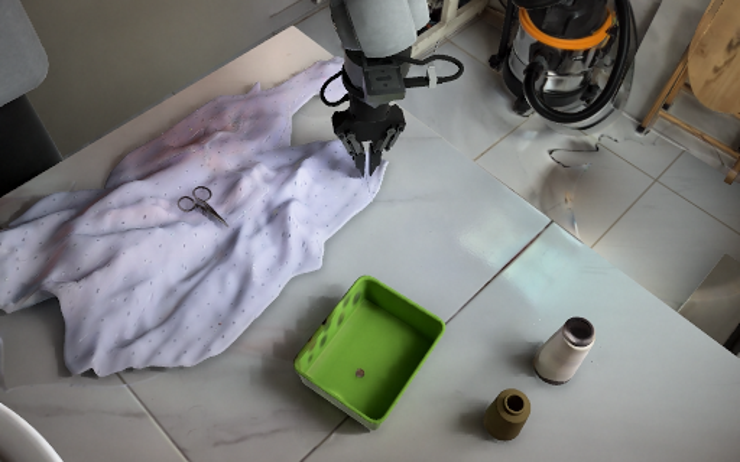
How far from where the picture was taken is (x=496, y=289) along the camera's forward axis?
33.62 inches

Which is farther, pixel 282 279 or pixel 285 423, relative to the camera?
pixel 282 279

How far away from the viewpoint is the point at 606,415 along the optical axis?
2.516 ft

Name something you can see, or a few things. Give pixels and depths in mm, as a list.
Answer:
- green plastic basket (405,337): 811 mm
- olive thread spool (510,423): 699 mm
- pale lavender fabric (126,302): 797 mm
- small dark scissors (210,210): 861 mm
- white thread cone (562,351): 722 mm

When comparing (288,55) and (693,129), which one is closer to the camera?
(288,55)

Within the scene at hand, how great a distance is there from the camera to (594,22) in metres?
1.944

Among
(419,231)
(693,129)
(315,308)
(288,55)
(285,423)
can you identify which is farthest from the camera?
(693,129)

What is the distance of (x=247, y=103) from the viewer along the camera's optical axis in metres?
0.993

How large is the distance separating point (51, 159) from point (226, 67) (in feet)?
0.998

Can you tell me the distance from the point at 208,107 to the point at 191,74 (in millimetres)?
1397

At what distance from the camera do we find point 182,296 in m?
0.823

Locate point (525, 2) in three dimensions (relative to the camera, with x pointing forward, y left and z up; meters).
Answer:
(1.978, -0.471, 0.695)

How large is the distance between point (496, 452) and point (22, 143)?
754 mm

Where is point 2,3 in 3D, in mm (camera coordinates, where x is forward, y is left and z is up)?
(754, 425, 263)

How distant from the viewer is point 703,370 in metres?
0.801

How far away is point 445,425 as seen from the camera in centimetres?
75.5

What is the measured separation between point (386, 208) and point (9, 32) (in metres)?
0.519

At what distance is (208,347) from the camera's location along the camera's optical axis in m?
0.783
